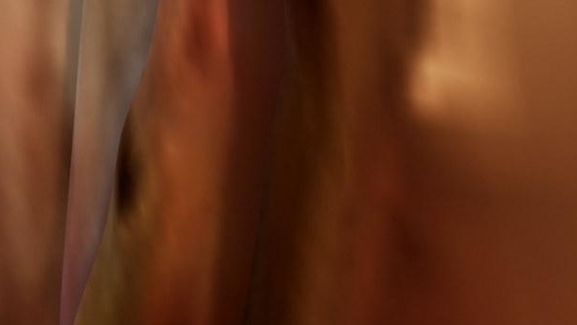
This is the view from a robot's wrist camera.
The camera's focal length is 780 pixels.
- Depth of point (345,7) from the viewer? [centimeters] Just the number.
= 10.4
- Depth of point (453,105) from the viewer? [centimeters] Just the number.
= 11.2
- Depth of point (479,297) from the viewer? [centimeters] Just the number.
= 11.8
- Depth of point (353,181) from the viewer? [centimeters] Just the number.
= 10.5
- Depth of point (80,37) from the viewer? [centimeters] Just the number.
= 14.6
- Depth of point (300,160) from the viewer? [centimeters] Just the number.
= 10.8
